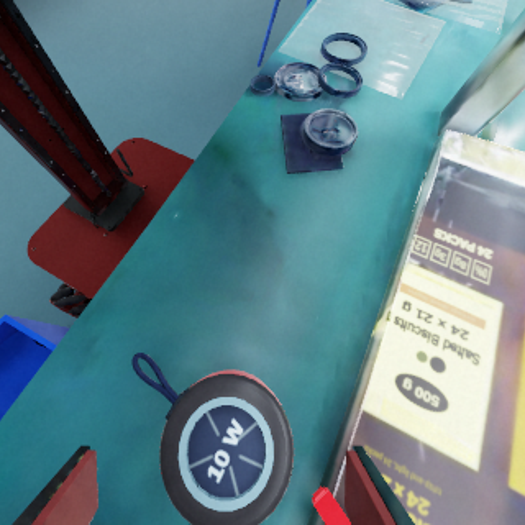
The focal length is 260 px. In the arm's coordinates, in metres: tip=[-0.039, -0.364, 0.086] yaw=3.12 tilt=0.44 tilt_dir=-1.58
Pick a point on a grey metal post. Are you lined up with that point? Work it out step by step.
Grey metal post: at (489, 86)
Spot straight below the gripper: (227, 444)
Offset right in the image ~ 0.272 m
Offset up in the image ~ 0.315 m
Image right, in the arm's axes = (cos(yaw), sin(yaw)) = (cos(3.12), sin(3.12)) = (-1.000, 0.022)
Image up, in the arm's axes = (-sin(yaw), cos(yaw)) = (-0.022, -1.000)
Move = offset right * image right + offset up * image up = 0.272 * (-1.000, 0.022) + 0.315 * (-0.022, -1.000) = (-0.279, -0.309) m
Target = tip + move = (-0.039, -0.364) + (-0.279, -0.309) = (-0.318, -0.673) m
Length of the move = sqrt((-0.279)**2 + (-0.309)**2) = 0.416 m
Lined up (within 0.02 m)? 0.416 >= 0.02, so no
